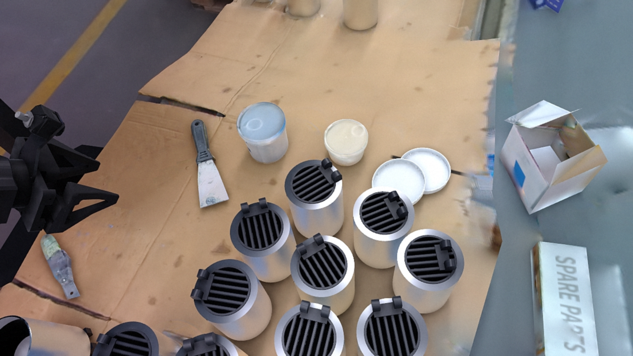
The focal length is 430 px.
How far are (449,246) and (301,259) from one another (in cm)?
18.9

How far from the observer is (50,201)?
0.485m

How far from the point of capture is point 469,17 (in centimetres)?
103.0

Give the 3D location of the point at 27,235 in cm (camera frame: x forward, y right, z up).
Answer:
(135.1, -90.4, -17.9)

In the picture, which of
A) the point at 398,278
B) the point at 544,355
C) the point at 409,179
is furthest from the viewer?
the point at 409,179

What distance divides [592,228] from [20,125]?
3.822 ft

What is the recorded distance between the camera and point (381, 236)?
574 millimetres

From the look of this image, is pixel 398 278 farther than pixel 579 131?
No

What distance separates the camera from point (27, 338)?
1.899ft

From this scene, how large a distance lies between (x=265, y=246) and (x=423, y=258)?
20.7 cm

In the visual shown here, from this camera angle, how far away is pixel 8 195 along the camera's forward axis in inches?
18.16

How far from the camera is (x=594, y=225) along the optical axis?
2.431 feet

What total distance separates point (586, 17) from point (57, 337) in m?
1.211

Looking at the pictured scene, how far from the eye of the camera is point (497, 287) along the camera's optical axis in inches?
27.63

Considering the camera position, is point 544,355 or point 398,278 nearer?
point 398,278

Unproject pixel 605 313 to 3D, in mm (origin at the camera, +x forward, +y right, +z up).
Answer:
(666, 444, -209)

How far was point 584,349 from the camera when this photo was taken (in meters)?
0.606

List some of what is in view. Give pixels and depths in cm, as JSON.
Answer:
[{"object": "long white box", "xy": [553, 334], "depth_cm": 62.0}, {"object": "silver cylinder", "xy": [273, 249], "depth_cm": 57.7}, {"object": "small white tub", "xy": [345, 147], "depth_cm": 73.2}, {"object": "open white box", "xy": [543, 137], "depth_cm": 79.7}, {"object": "scraper", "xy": [59, 256], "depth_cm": 70.8}, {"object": "putty knife", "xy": [214, 186], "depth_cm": 75.5}]
